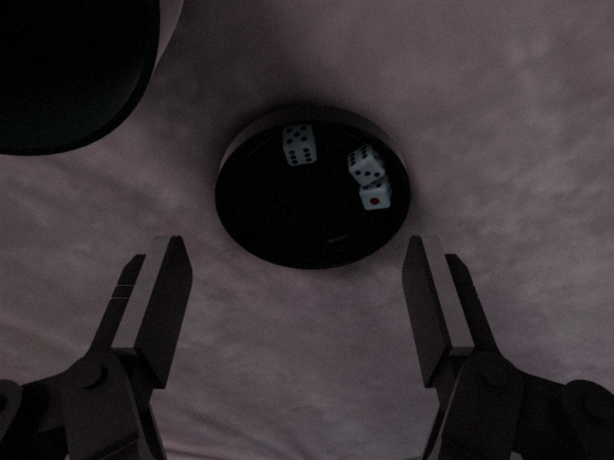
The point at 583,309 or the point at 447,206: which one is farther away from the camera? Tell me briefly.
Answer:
The point at 583,309 is the more distant one.
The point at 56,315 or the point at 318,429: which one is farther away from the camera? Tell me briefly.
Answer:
The point at 318,429 is the more distant one.
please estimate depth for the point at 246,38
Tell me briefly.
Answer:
That's 136 millimetres.
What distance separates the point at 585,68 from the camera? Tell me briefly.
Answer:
About 143 millimetres from the camera.
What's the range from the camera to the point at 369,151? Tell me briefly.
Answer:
The depth is 155 millimetres.
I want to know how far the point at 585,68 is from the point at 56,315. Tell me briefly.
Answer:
roughly 303 millimetres
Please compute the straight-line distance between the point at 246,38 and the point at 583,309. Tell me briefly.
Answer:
About 253 millimetres apart.
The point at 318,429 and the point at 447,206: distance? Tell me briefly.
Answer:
Roughly 301 millimetres in a straight line.
